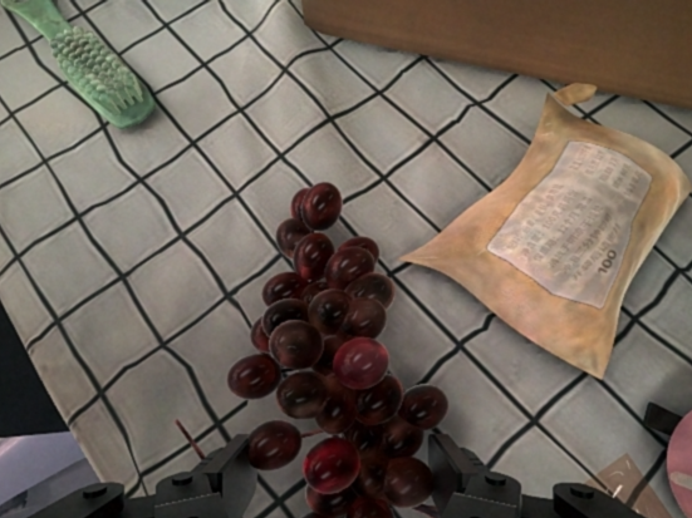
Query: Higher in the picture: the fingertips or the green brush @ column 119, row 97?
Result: the green brush @ column 119, row 97
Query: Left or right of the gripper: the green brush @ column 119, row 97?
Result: left
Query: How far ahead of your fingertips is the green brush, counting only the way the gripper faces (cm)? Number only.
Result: 6.4
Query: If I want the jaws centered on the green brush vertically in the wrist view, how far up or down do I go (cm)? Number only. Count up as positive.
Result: +18.1
